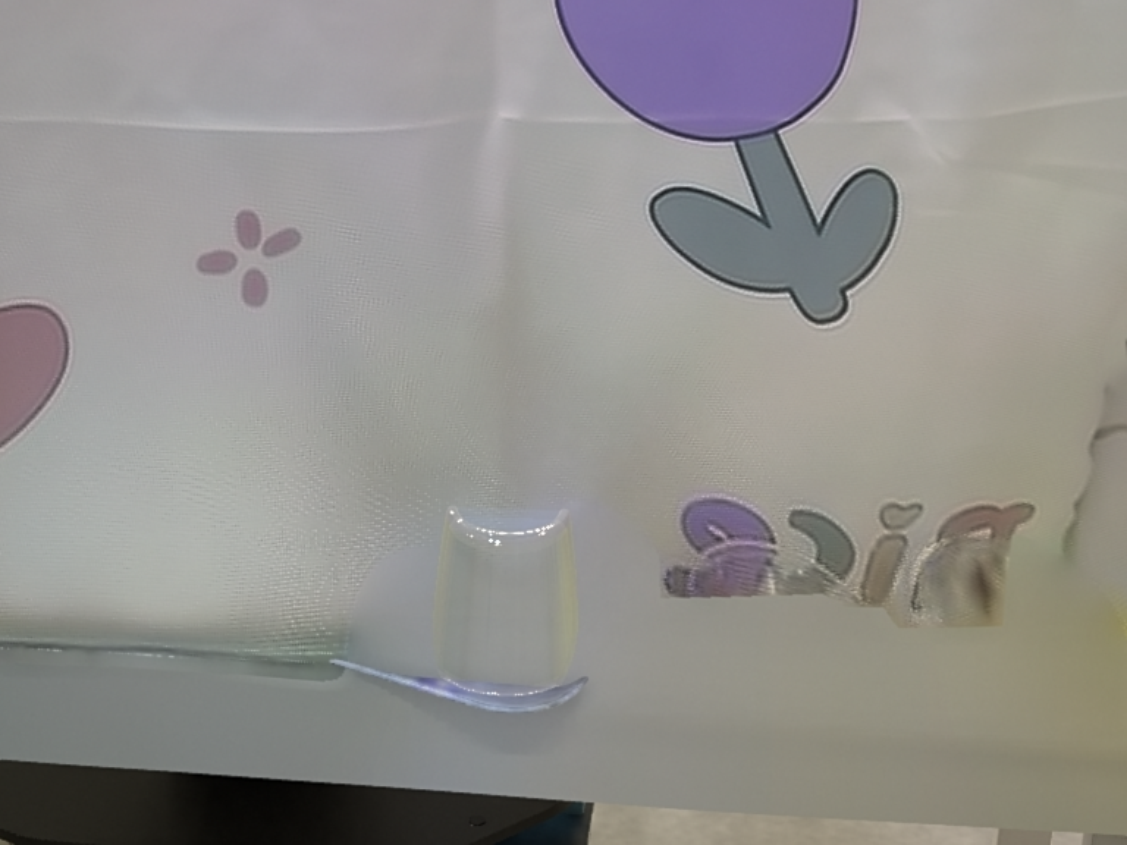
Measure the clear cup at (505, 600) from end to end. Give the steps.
Actual size ≈ 9.5 cm
Opposite edges: (503, 695), (508, 509)
Size in the image = √((508 - 503)² + (695 - 509)²) = 186 px
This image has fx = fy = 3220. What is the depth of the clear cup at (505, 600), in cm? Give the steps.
Depth = focal length · actual size / size in the image = 3220 · 9.5 / 186 = 164.5 cm
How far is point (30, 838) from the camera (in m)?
2.321
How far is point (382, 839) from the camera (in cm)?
233.2
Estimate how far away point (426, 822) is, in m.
2.353
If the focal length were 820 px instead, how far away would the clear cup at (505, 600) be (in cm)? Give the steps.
Depth = focal length · actual size / size in the image = 820 · 9.5 / 186 = 41.9 cm
